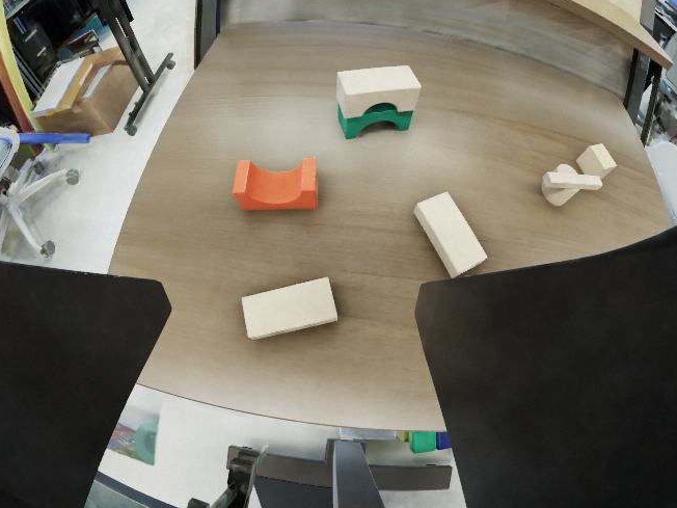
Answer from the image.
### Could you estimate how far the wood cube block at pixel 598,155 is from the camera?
242 millimeters

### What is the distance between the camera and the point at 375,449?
773 millimeters

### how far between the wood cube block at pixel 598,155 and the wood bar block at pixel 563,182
100 millimeters

